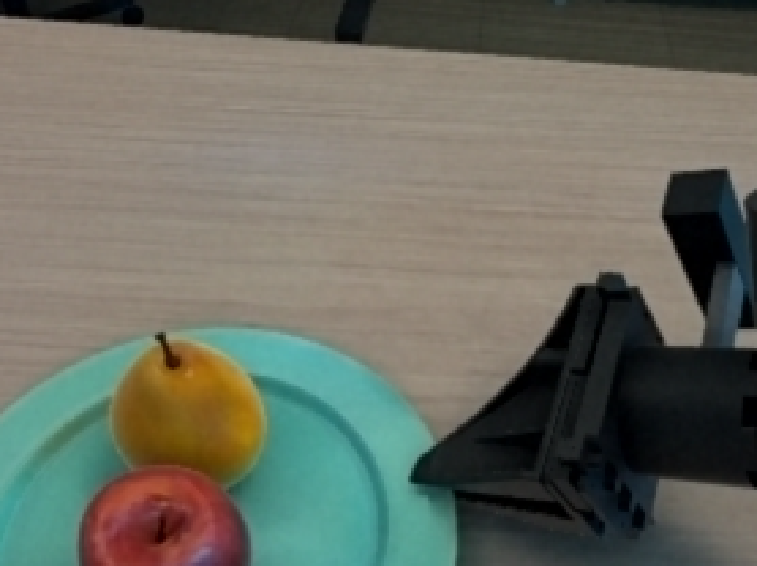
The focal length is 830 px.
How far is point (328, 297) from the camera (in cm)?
50.4
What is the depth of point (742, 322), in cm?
40.7
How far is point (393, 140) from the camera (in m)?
0.627
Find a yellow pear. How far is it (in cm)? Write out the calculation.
Position in the image: (202, 395)
Opposite edges: (114, 394), (266, 425)
Apparent size = sqrt((266 - 114)^2 + (425 - 394)^2) = 155 px
Real size ≈ 6.7 cm
Depth = focal length * real size / apparent size = 830 * 6.7 / 155 = 35.9 cm
